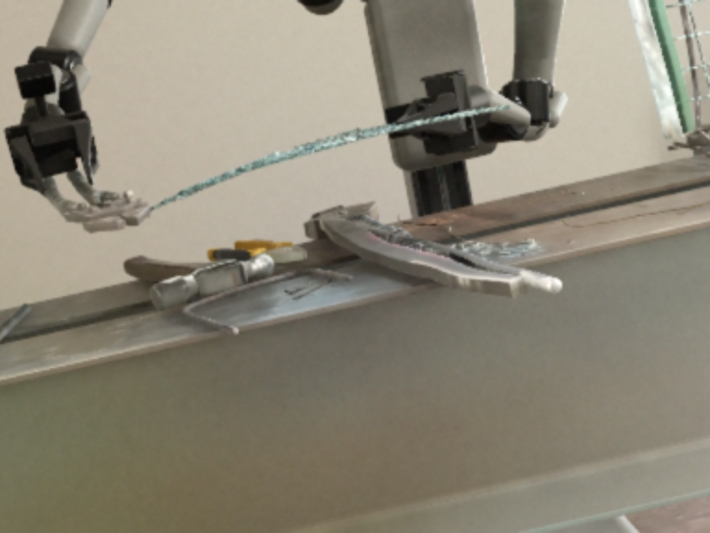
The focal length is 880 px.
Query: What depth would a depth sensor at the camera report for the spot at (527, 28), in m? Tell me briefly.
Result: The spot at (527, 28) is at a depth of 1.41 m.
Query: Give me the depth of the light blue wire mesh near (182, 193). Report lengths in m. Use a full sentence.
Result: The light blue wire mesh near (182, 193) has a depth from the camera of 1.01 m.
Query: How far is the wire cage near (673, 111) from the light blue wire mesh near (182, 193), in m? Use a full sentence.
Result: The actual distance between the wire cage near (673, 111) and the light blue wire mesh near (182, 193) is close to 0.64 m.
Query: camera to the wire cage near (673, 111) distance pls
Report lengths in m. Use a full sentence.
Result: The z-distance from the camera to the wire cage near (673, 111) is 1.16 m.
